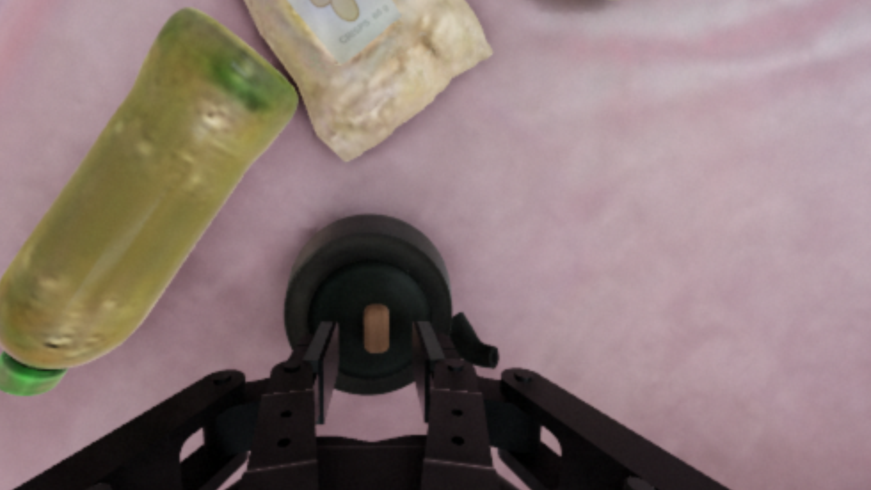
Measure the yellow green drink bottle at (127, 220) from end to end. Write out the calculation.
Physical span: about 18.2 cm
Endpoints: (30, 367), (246, 42)
Apparent span = sqrt((246 - 30)^2 + (367 - 42)^2) = 390 px
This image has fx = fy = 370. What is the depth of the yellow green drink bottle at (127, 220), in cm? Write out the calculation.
Depth = focal length * physical span / apparent span = 370 * 18.2 / 390 = 17.3 cm
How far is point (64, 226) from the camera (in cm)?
16.1
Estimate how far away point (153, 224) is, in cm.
16.8
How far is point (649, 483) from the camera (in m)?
0.067
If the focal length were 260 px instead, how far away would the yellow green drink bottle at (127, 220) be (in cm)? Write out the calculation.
Depth = focal length * physical span / apparent span = 260 * 18.2 / 390 = 12.1 cm
